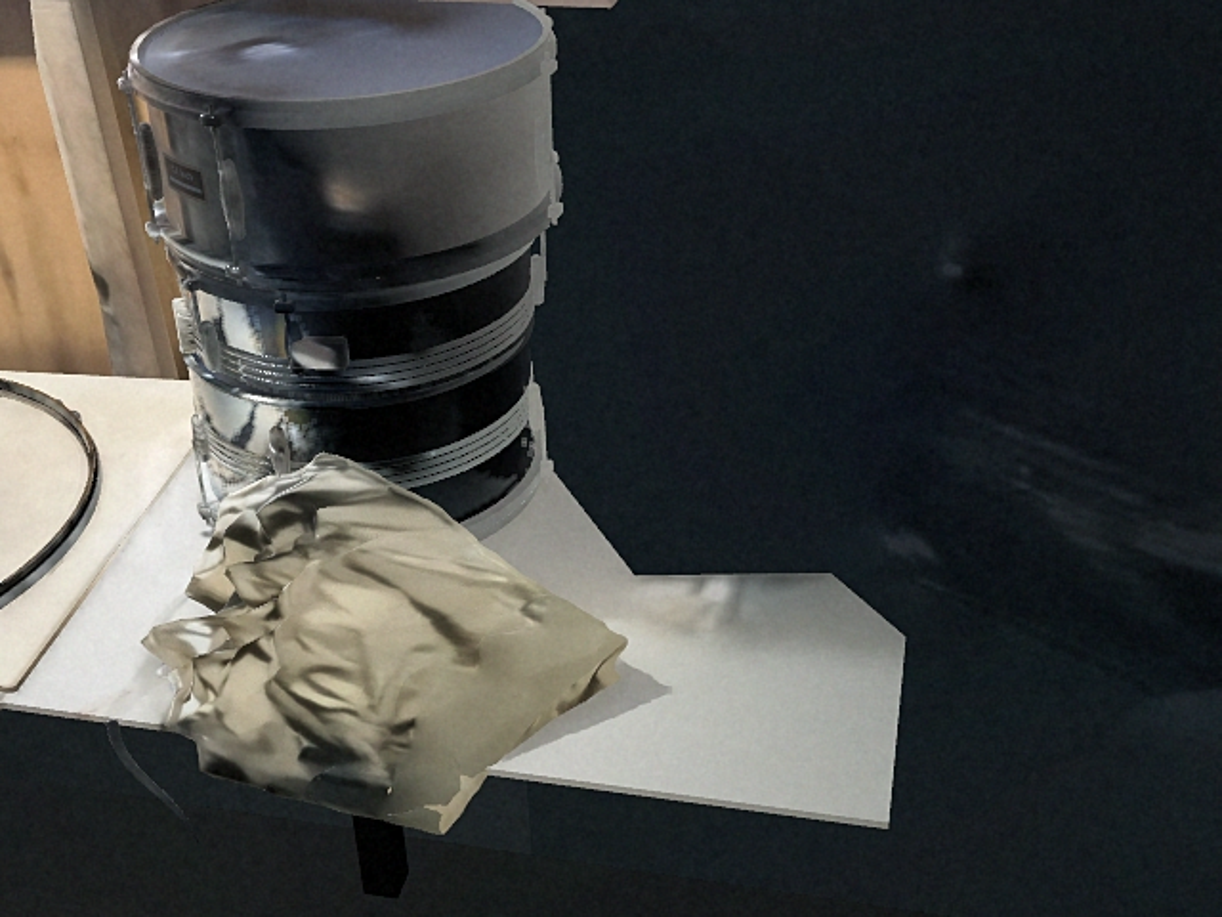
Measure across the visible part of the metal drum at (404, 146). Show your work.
Real span ~ 37.1 cm
Edges: (137, 146), (551, 146)
Span in the image = 551 - 137 = 414 px
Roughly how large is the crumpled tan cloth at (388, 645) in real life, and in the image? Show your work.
Real span ~ 28.6 cm
Edges: (302, 800), (458, 522)
Span in the image = sqrt((458 - 302)**2 + (800 - 522)**2) = 319 px
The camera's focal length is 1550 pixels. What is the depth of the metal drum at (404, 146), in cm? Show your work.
Depth = focal length * real span / span in the image = 1550 * 37.1 / 414 = 138.9 cm
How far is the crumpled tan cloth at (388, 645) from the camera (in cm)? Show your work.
Depth = focal length * real span / span in the image = 1550 * 28.6 / 319 = 139.0 cm
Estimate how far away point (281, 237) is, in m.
1.336
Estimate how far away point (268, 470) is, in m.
1.481
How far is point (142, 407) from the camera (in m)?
1.792
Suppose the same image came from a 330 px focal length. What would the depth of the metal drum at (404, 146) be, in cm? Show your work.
Depth = focal length * real span / span in the image = 330 * 37.1 / 414 = 29.6 cm
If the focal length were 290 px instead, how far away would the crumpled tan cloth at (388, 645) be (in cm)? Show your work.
Depth = focal length * real span / span in the image = 290 * 28.6 / 319 = 26.0 cm
